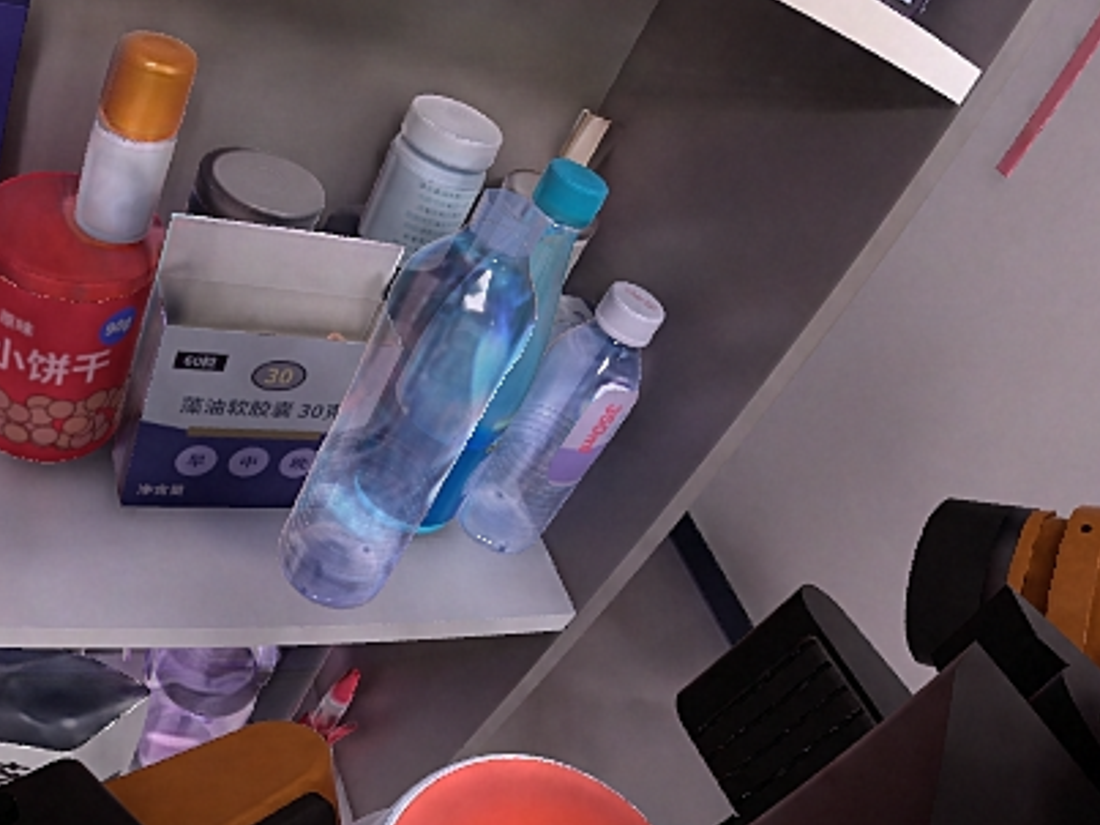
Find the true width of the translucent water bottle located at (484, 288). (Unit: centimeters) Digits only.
5.5

